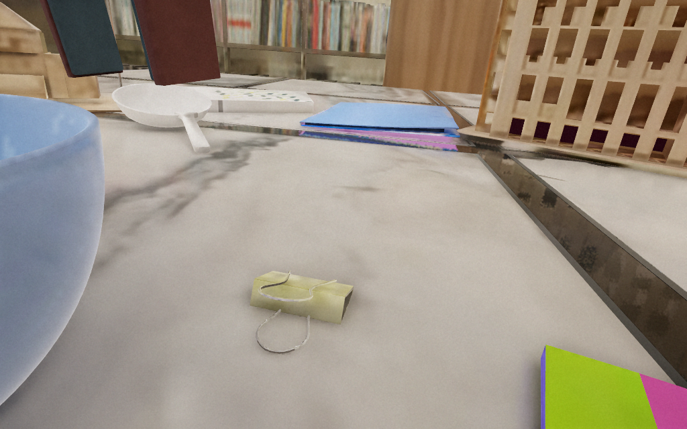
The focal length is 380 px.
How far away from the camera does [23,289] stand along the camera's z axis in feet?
0.239

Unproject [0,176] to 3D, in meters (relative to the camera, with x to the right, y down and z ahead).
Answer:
(-0.058, -0.006, 0.064)

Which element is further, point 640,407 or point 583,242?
point 583,242

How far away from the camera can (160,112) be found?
20.51 inches

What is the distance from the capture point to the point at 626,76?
0.439 meters

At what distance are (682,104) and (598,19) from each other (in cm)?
15.5

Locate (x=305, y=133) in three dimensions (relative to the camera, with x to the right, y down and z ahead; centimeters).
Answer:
(-5.2, -11.0, 51.2)

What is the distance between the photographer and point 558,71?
18.73 inches

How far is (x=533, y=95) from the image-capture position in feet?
1.637

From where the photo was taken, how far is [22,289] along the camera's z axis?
7.3 centimetres

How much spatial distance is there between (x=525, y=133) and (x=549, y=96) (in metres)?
0.092

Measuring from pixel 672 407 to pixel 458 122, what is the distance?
0.668m

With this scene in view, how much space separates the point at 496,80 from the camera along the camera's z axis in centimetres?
58.6

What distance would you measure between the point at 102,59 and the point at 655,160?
576 millimetres

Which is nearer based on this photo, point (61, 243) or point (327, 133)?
point (61, 243)

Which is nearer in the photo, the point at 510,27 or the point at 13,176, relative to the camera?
the point at 13,176

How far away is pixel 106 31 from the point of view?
6.21 inches
